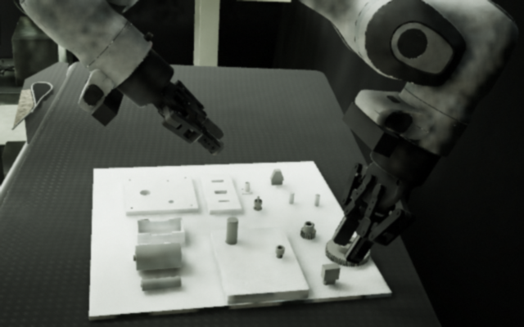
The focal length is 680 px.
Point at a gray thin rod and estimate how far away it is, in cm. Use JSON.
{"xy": [161, 281], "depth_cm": 85.3}
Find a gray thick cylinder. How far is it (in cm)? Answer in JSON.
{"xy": [152, 257], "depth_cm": 87.8}
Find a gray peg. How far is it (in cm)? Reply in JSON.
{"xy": [231, 226], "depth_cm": 92.3}
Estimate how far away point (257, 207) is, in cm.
104.8
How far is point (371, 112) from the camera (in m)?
0.77
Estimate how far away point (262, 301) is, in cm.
85.0
